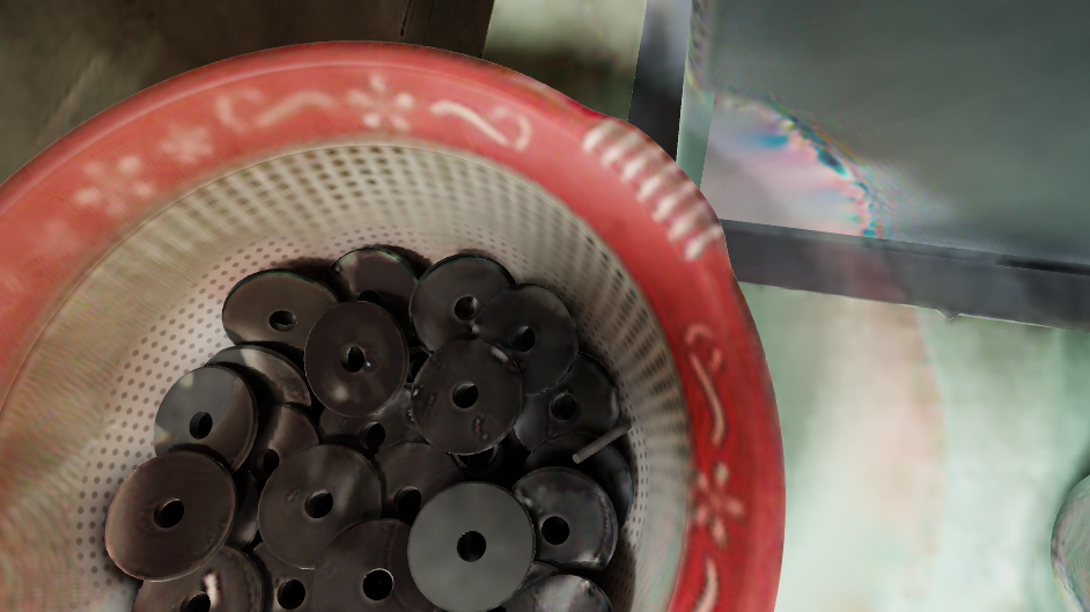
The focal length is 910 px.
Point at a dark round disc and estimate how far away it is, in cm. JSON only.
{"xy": [486, 370], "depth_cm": 24.5}
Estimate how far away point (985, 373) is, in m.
0.266
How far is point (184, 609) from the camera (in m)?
0.223
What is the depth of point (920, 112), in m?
0.197
